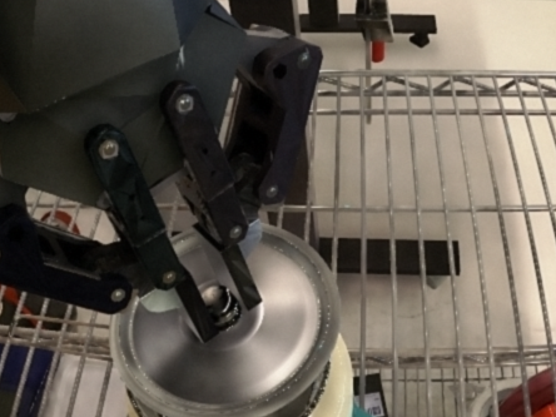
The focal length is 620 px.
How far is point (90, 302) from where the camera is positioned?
0.192 m

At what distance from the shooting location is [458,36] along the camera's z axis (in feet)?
5.519

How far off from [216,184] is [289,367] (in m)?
0.085

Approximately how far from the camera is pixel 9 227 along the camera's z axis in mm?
163

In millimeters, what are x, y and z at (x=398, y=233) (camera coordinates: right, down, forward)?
(254, 54, 1290)

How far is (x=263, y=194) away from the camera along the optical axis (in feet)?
0.707

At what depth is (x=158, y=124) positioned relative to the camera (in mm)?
180

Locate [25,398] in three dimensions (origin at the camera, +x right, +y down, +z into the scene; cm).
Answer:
(-34.0, 26.1, 76.9)

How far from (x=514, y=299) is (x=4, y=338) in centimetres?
36.4

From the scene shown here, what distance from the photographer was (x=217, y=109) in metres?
0.192

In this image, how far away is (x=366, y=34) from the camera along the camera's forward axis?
2.104 feet

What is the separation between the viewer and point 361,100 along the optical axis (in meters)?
0.517

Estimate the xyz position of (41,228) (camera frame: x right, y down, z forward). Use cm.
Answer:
(-7.9, 0.7, 19.8)

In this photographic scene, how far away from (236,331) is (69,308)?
21.0cm

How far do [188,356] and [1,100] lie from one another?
5.39 inches

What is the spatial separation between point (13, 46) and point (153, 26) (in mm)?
33

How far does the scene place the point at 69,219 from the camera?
4.444ft

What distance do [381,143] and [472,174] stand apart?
0.230 metres
